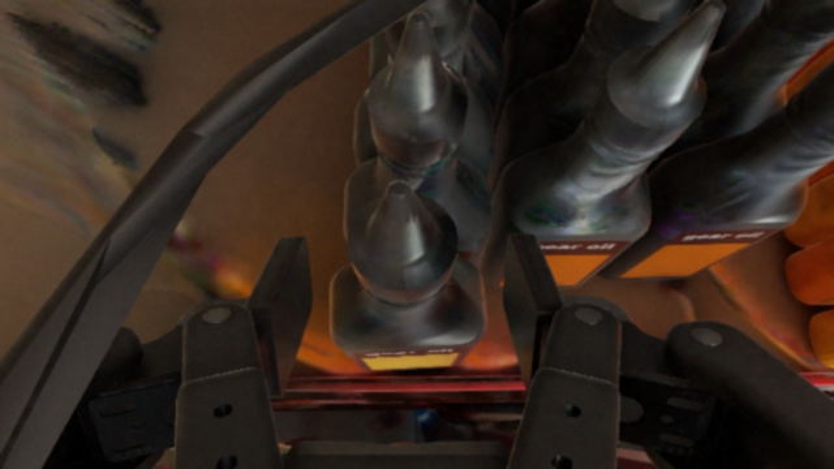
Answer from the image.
Query: After going 31 cm forward, am I still short of the spot at x=257, y=228?
Result: no
Query: After going 13 cm forward, am I still short of the spot at x=267, y=17?
Result: yes
Query: After going 30 cm forward, am I still short of the spot at x=243, y=249?
Result: no
Query: how much sideways and how much vertical for the gripper to target the spot at x=267, y=17
Use a full sentence.
Result: Getting the TCP in line with the spot at x=267, y=17 takes 9.7 cm to the left and 5.0 cm up.
